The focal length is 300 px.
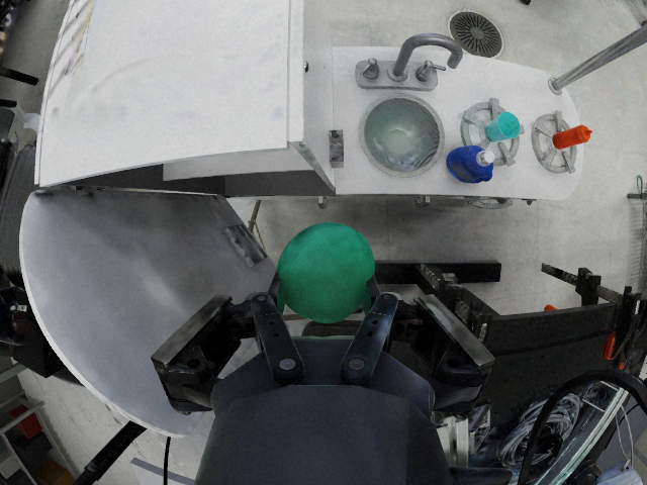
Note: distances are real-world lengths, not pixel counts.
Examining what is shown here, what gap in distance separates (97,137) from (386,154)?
1.674 feet

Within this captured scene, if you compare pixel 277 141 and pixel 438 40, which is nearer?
pixel 277 141

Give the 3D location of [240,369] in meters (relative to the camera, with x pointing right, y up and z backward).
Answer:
(-0.032, -0.049, -0.104)

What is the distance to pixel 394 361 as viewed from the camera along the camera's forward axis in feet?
0.358

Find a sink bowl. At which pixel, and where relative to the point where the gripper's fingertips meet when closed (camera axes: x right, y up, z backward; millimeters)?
[405,137], offset (169, 242, -366)

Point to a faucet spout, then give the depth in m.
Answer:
(422, 40), 0.340 m

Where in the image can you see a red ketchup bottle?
(584, 134)

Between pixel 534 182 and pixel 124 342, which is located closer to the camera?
pixel 124 342

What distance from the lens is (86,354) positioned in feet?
0.494

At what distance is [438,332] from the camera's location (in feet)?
0.415

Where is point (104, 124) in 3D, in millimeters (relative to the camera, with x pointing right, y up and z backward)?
(-162, 87, -164)

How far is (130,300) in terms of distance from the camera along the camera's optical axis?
0.738 feet

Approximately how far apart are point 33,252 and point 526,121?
769 mm

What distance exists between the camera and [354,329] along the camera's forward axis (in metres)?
0.297

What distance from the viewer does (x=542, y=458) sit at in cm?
27.1

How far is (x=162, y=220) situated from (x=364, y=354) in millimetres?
346

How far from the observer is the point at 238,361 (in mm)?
308

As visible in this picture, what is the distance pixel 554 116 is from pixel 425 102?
303 millimetres

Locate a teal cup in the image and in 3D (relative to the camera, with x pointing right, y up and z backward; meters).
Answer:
(496, 130), at (0.301, 0.194, -0.426)

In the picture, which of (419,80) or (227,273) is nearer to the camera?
(227,273)

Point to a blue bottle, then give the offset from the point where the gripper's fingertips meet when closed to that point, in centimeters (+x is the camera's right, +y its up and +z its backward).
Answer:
(465, 156), offset (22.5, 16.5, -22.0)

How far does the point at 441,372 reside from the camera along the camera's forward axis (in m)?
0.103
